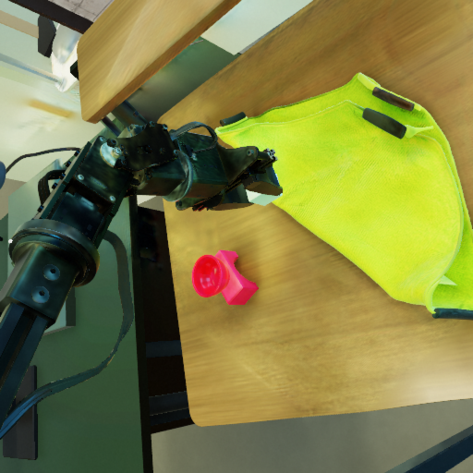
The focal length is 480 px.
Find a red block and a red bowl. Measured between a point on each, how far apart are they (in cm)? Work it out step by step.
Red block: at (236, 291), depth ≈ 53.6 cm
Red bowl: at (207, 269), depth ≈ 55.6 cm
Difference across the image ≈ 4.1 cm
Depth difference = 55.6 - 53.6 = 2.0 cm
Total distance = √(difference across the image² + depth difference²) = √(4.1² + 2.0²) = 4.6 cm
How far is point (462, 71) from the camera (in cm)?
42.1
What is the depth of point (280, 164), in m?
0.523
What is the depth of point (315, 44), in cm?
53.3
